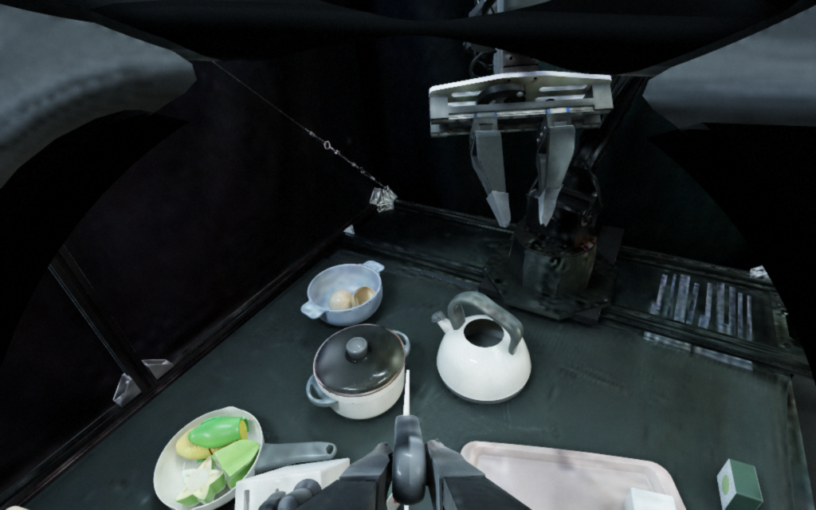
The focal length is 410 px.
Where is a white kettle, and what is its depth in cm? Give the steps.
Location: (471, 348)
Endpoints: (467, 291), (493, 403)
Size in the image = √((493 - 467)² + (403 - 291)²) = 115 px
Real size ≈ 14.4 cm
Distance from the camera = focal length · real size / size in the image = 410 · 14.4 / 115 = 51.3 cm
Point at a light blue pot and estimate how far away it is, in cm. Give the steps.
Location: (366, 274)
Endpoints: (307, 289), (382, 295)
Size in the image = √((382 - 307)² + (295 - 289)²) = 75 px
Real size ≈ 12.1 cm
Distance from the camera = focal length · real size / size in the image = 410 · 12.1 / 75 = 66.1 cm
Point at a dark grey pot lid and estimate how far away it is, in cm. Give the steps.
Location: (364, 346)
Endpoints: (314, 375), (403, 345)
Size in the image = √((403 - 314)² + (375 - 345)²) = 94 px
Real size ≈ 11.7 cm
Distance from the camera = focal length · real size / size in the image = 410 · 11.7 / 94 = 51.0 cm
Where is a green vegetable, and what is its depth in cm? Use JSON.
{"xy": [225, 432], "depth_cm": 47.5}
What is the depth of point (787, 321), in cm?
69.9
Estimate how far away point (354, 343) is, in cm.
51.3
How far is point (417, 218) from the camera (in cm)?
93.0
